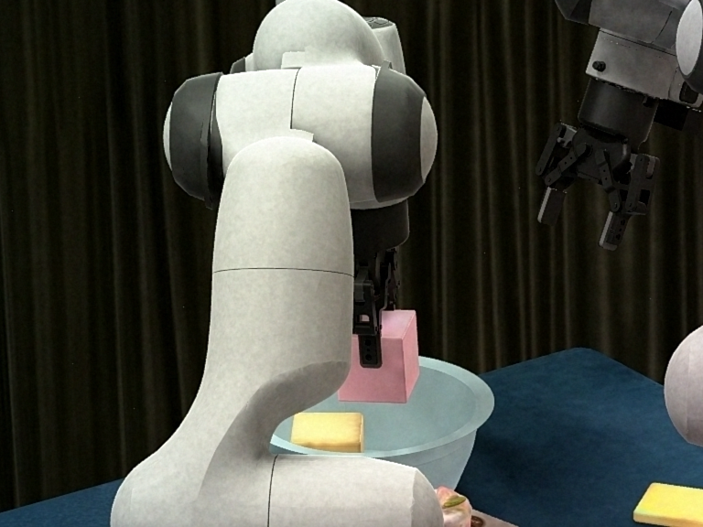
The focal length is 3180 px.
**Question:** is the spot at pixel [680, 383] behind the yellow sponge block seen at [690, 503] depth-wise
Return a boolean.
**Answer:** false

**Question:** is the spot at pixel [358, 259] behind the spot at pixel [256, 515] depth-wise
Return a boolean.
**Answer:** true

**Question:** is the spot at pixel [275, 417] behind the spot at pixel [378, 379] depth-wise
Return a boolean.
**Answer:** false

**Question:** Estimate the camera's range to the spot at pixel [224, 391]. [feet] Round it. Answer in a sentence.
**Answer:** From the viewpoint of this photo, the spot at pixel [224, 391] is 8 feet away.

**Question:** The spot at pixel [242, 464] is how far from the yellow sponge block seen at [690, 503] (feet)? Round it. Answer in a sentence.
**Answer:** The segment joining the yellow sponge block seen at [690, 503] and the spot at pixel [242, 464] has a length of 3 feet.

**Question:** Please tell me the depth of the spot at pixel [242, 464] as seen from the camera. [feet] Round it. Answer in a sentence.
**Answer:** Measured from the camera, the spot at pixel [242, 464] is 8 feet away.

**Question:** How far is the spot at pixel [680, 383] to the spot at pixel [378, 379] (feet)? Round it. Answer in a sentence.
**Answer:** In the real scene, the spot at pixel [680, 383] and the spot at pixel [378, 379] are separated by 2 feet, point to point.

